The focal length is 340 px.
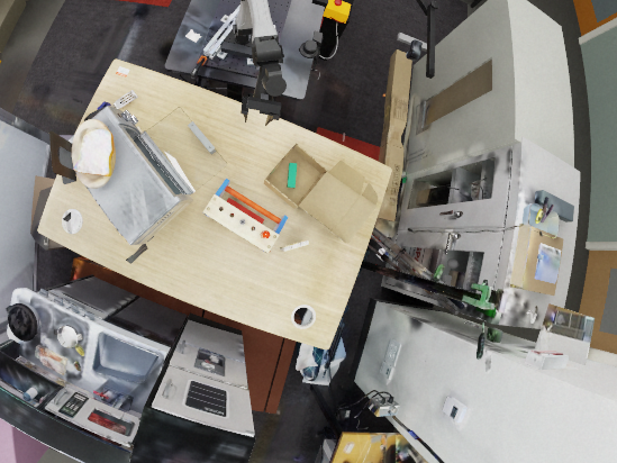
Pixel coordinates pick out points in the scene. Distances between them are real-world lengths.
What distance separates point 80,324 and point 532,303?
1717 mm

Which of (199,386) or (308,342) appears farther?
(308,342)

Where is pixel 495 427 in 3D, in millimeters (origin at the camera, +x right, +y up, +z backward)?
(623, -657, -885)

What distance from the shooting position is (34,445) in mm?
989

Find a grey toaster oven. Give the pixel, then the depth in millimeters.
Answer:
(153,201), 888 millimeters

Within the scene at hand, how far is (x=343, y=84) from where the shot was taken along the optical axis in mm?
2096

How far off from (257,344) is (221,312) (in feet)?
2.35

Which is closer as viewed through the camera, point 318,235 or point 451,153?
point 318,235

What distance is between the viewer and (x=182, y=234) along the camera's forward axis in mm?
1137

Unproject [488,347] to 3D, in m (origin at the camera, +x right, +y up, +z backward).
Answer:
(0.671, -0.439, -1.099)

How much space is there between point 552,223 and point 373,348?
1202 millimetres

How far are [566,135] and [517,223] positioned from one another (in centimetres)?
59.6

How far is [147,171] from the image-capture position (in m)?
0.88

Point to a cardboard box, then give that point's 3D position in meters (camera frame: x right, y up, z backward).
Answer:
(342, 210), at (0.115, 0.070, -1.148)

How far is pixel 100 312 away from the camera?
45.28 inches

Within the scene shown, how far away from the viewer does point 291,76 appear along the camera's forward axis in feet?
4.19

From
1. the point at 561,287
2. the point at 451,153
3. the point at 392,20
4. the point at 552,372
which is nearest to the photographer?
the point at 552,372

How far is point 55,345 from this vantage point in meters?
0.96

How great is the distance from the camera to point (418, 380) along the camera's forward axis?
139.3 centimetres
